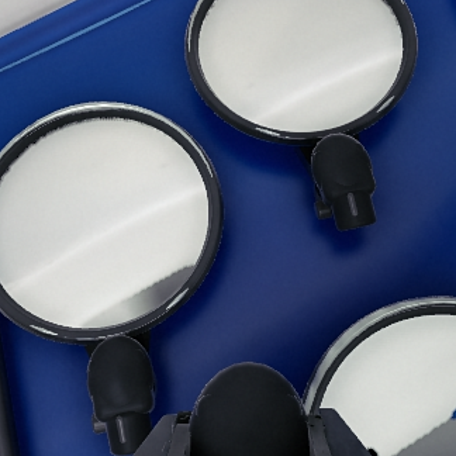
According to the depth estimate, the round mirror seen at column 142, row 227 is 18 cm from the camera.
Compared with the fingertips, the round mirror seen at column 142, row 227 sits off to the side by 3 cm to the left.
